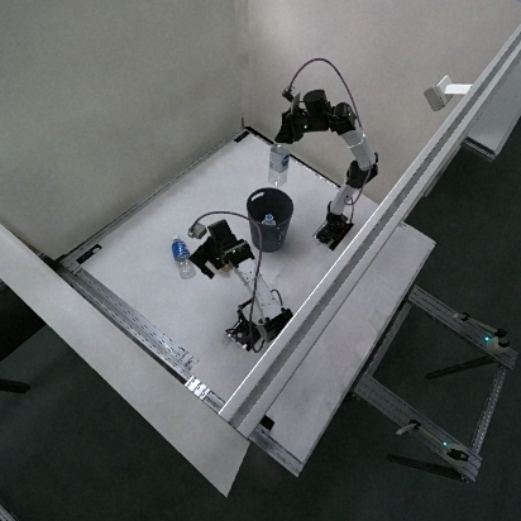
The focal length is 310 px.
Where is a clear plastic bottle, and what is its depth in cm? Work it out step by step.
Location: (278, 173)
Edge pixels: (277, 186), (280, 143)
Size in pixels = √((280 − 277)² + (186 − 143)²) = 43 px
Actual size ≈ 16.8 cm
Distance from the camera = focal length × actual size ÷ size in pixels = 310 × 16.8 ÷ 43 = 121.1 cm
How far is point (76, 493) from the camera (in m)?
1.550
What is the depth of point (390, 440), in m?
1.858
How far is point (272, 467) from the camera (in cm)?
113.2
